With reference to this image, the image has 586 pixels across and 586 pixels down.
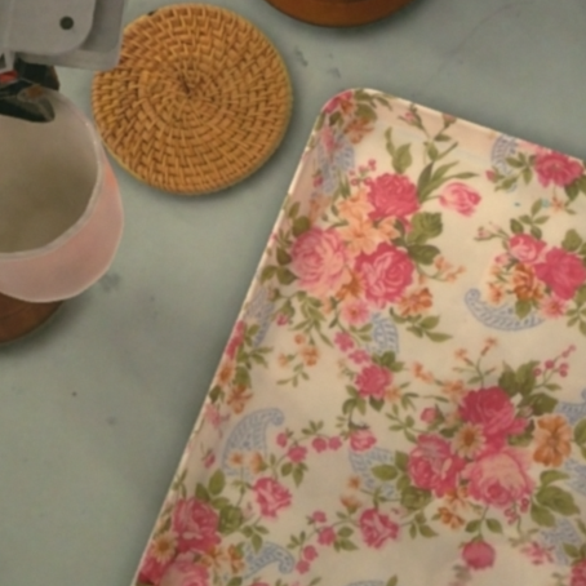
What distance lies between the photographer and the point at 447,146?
1425 mm

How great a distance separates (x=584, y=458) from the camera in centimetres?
137.9

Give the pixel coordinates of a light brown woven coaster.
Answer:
(172, 81)

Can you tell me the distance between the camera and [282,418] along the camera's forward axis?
138.9 centimetres

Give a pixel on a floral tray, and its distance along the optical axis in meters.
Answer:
(359, 518), 1.374 meters

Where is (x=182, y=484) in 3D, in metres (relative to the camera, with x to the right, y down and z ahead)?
(-0.053, 0.092, 1.369)

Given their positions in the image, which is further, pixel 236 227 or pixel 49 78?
pixel 236 227

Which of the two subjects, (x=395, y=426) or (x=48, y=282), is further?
(x=395, y=426)

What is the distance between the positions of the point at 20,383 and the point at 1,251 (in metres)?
0.07

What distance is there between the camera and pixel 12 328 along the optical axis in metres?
1.40

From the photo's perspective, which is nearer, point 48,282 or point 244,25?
point 48,282

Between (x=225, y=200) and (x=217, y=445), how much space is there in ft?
0.42

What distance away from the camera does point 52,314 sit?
1.40 meters

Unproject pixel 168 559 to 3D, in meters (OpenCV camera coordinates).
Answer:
(-0.060, 0.128, 1.366)

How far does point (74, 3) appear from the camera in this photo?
3.659 ft

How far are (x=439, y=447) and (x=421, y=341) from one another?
54 mm

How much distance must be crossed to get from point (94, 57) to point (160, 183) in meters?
0.30

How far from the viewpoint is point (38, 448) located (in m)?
1.39

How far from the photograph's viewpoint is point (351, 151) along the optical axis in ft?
4.69
